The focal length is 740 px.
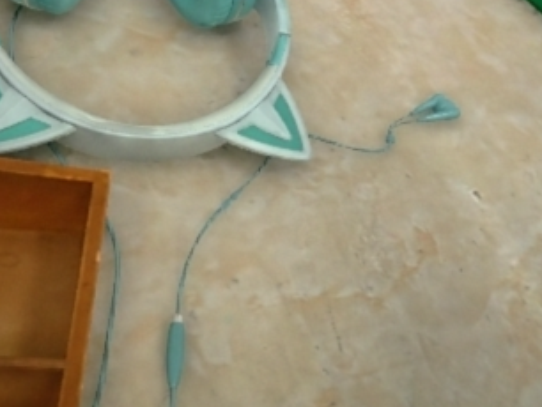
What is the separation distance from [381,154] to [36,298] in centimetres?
21.5

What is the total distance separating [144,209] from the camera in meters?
0.384

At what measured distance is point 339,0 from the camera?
0.530m

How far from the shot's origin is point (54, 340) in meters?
0.329

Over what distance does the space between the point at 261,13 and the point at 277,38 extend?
1.59 inches

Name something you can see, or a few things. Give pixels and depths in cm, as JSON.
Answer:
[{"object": "light blue headphone cable", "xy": [178, 349], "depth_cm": 34.0}]

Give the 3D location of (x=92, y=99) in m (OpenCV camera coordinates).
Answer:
(-0.099, -0.058, 0.417)

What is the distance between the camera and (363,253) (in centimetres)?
40.2

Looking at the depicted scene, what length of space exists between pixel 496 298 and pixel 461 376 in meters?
0.055

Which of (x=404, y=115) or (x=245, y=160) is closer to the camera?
(x=245, y=160)

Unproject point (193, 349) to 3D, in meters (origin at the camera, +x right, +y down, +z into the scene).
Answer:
(-0.034, 0.065, 0.347)

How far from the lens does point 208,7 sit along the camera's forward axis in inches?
17.24

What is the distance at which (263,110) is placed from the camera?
1.318 feet

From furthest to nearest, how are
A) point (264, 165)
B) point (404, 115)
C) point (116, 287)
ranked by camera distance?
point (404, 115), point (264, 165), point (116, 287)

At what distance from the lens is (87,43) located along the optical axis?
1.449 feet

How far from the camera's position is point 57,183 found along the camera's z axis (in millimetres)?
326

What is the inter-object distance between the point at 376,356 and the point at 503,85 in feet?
0.813

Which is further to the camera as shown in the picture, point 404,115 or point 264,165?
point 404,115
